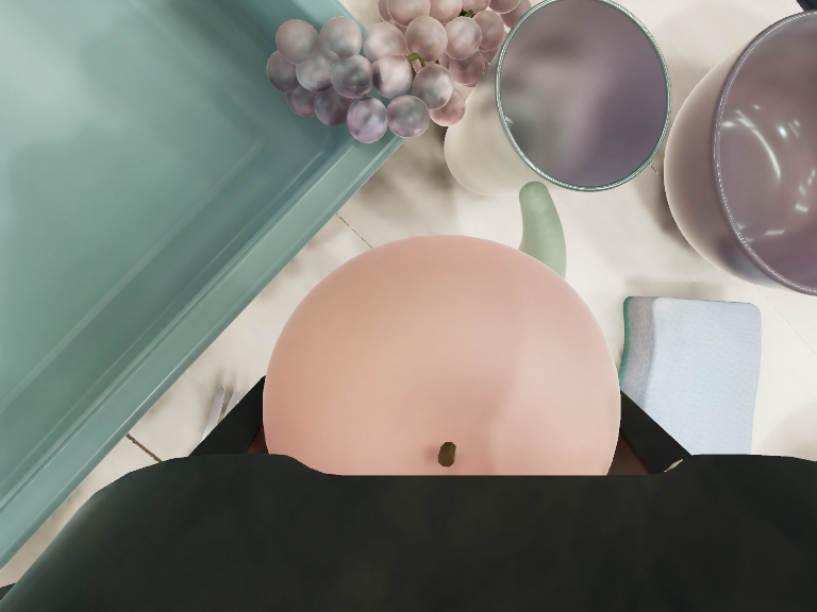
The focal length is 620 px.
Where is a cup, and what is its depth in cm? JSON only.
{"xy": [584, 94], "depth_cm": 28.7}
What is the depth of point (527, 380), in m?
0.100
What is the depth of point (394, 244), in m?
0.120
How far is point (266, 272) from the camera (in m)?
0.242
